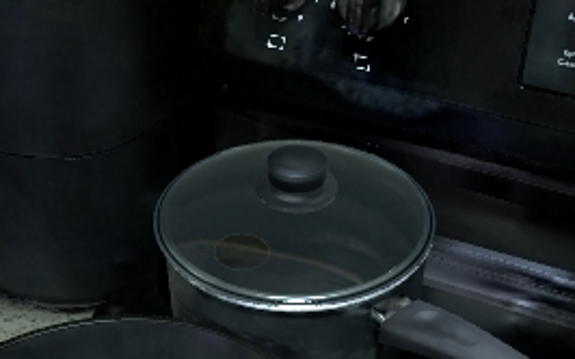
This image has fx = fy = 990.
quick q: the spot at pixel <68, 33> under 100cm from the cam?
A. No
B. Yes
Answer: B. Yes
The dark saucepan at <333, 357> is how far from the camera?
A. 34.8cm
B. 66.3cm
Answer: B. 66.3cm
Which of the air fryer at <104, 238> and the glass lid at <282, 254> is at the greater distance from the camera?
A. the glass lid
B. the air fryer
Answer: B. the air fryer
Say the depth of the spot at pixel <336, 325>.
A. 10.8cm
B. 35.6cm
C. 19.6cm
D. 64.6cm
Answer: D. 64.6cm
